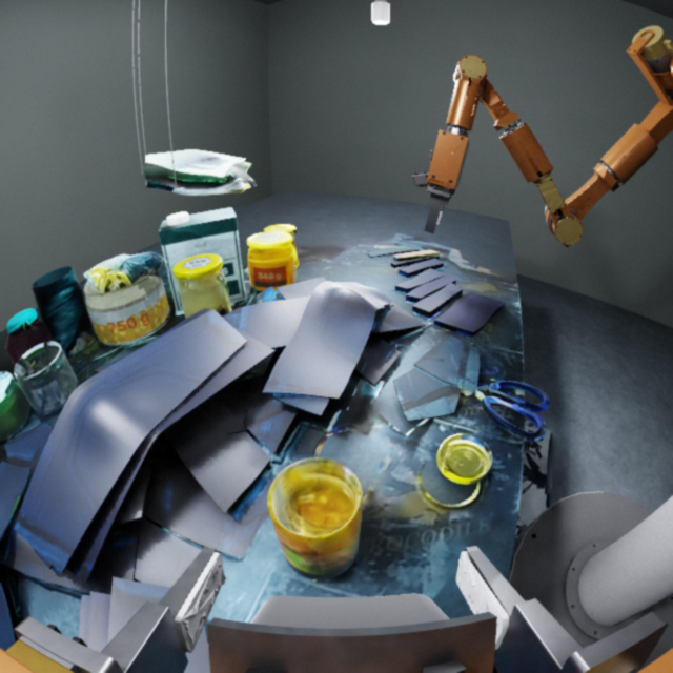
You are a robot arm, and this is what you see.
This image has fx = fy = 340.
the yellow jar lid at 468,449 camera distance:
330 mm.
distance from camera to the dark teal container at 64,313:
426 mm.
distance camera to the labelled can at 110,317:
454 mm.
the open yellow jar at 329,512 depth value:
222 mm.
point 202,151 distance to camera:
391 mm.
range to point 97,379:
255 mm.
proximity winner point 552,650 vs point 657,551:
Point 552,650.
